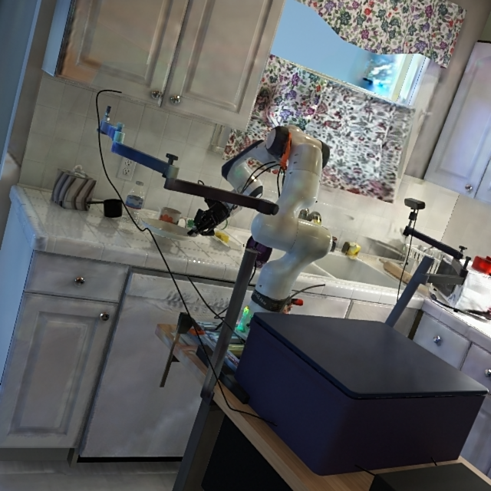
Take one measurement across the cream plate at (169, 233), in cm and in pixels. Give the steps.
Physical span: about 20.2 cm
Opposite edges: (141, 221), (194, 239)
Apparent span = sqrt((194 - 141)^2 + (239 - 221)^2) = 56 px
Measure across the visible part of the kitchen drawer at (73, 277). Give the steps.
Physical span: about 32.3 cm
Opposite edges: (28, 270), (123, 285)
Apparent span = sqrt((123 - 28)^2 + (285 - 270)^2) = 96 px
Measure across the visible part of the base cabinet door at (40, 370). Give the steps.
Physical span: about 32.9 cm
Opposite edges: (6, 362), (95, 384)
Apparent span = sqrt((95 - 6)^2 + (384 - 362)^2) = 92 px
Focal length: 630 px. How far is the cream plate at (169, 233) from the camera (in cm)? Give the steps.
Distance = focal length * physical span / apparent span = 630 * 20.2 / 56 = 227.2 cm
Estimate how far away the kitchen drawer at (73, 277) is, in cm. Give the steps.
Distance = focal length * physical span / apparent span = 630 * 32.3 / 96 = 212.0 cm
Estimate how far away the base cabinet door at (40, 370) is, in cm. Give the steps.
Distance = focal length * physical span / apparent span = 630 * 32.9 / 92 = 225.3 cm
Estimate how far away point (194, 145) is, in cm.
281.6
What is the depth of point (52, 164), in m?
2.577
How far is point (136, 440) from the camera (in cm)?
244.4
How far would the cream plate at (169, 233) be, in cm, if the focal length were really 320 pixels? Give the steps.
Distance = focal length * physical span / apparent span = 320 * 20.2 / 56 = 115.4 cm
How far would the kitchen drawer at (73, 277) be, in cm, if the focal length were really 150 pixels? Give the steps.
Distance = focal length * physical span / apparent span = 150 * 32.3 / 96 = 50.5 cm
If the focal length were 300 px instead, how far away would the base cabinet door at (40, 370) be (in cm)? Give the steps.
Distance = focal length * physical span / apparent span = 300 * 32.9 / 92 = 107.3 cm
